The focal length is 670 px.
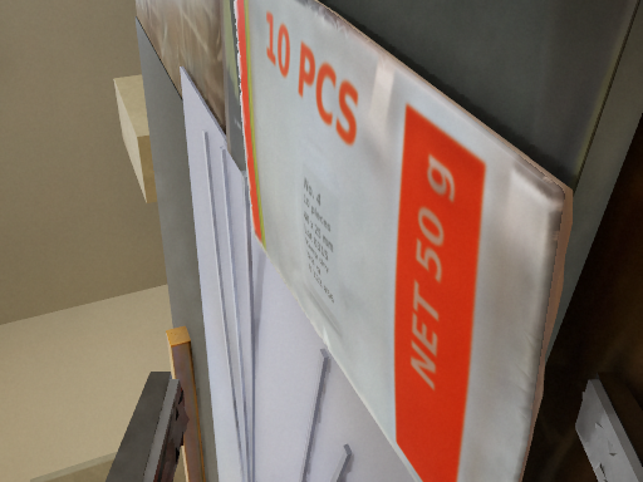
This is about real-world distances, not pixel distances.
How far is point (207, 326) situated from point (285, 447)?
220mm

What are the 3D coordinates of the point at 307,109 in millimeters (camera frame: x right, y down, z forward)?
(-5, -42, 211)

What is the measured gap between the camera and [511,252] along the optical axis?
5.03 inches

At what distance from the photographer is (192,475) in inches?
38.86

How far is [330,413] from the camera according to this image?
32.8cm

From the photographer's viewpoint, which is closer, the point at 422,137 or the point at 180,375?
the point at 422,137

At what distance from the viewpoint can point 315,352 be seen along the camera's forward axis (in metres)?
0.33

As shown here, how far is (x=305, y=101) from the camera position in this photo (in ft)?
0.69

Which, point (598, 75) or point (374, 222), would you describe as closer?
point (598, 75)

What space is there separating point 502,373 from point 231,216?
30.8 cm

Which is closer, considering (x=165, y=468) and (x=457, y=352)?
(x=165, y=468)

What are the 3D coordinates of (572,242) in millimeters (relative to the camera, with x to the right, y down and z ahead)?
(52, 0, 137)

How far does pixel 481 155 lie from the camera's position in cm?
12.8

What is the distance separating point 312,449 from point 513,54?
0.961ft

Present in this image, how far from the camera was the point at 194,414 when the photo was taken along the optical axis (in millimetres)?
893

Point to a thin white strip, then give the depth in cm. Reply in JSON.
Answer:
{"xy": [227, 205], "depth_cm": 42.8}

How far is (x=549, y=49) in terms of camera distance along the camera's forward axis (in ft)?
0.40

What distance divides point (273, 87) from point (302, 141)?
33 millimetres
